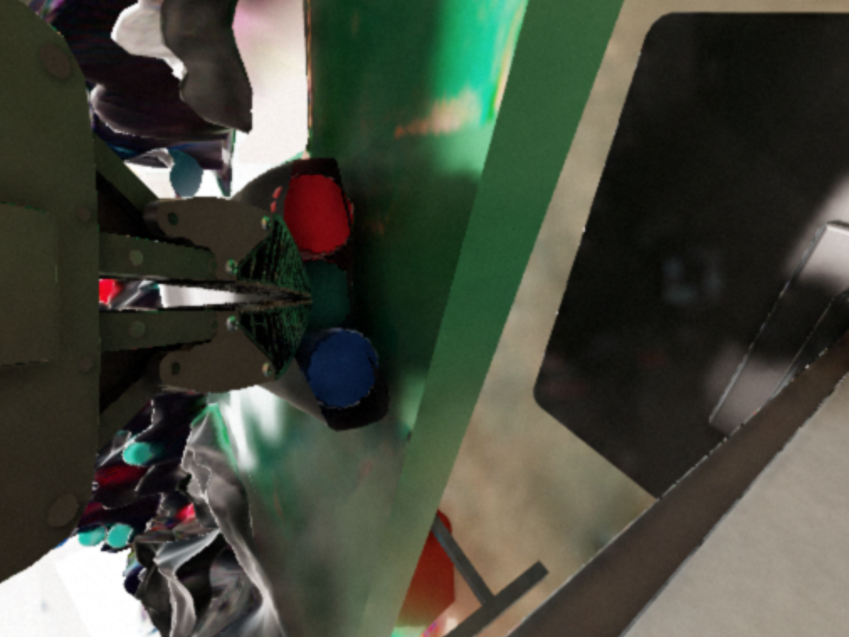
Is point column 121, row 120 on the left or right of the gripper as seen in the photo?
Left.
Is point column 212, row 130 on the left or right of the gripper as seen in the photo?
Left.
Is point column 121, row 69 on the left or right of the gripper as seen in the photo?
Left.
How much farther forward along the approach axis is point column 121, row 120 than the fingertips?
3 in.
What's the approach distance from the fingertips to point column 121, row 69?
2 in.
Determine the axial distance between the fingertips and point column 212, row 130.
4 in.
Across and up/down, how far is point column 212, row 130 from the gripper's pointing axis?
Left 5 in, up 5 in.
